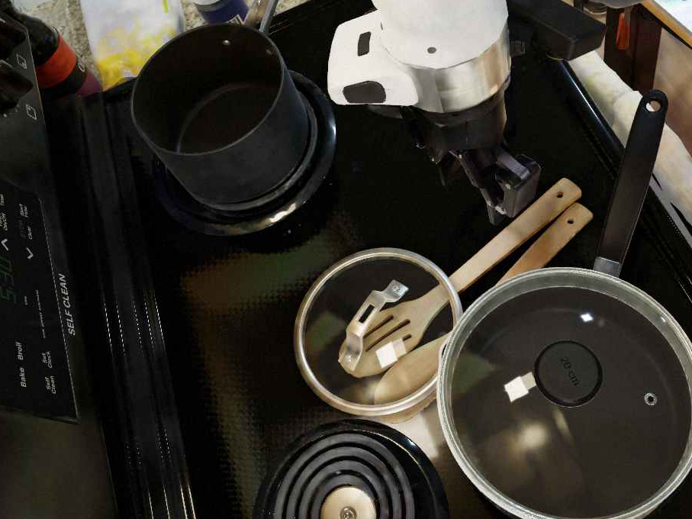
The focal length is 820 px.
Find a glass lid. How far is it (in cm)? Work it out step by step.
Location: (400, 322)
Edge pixels: (344, 411), (402, 249)
Span in pixels = sqrt((402 - 344)**2 + (411 - 249)**2) = 172 px
Physical span ~ 17.6 cm
Distance = focal length * physical span / span in pixels = 820 * 17.6 / 172 = 83.9 cm
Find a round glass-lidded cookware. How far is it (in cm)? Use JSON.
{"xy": [561, 412], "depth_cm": 64.1}
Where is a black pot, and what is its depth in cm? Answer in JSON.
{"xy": [249, 118], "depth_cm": 99.4}
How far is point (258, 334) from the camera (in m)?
0.87
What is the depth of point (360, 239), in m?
0.90
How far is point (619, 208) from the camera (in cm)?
74.3
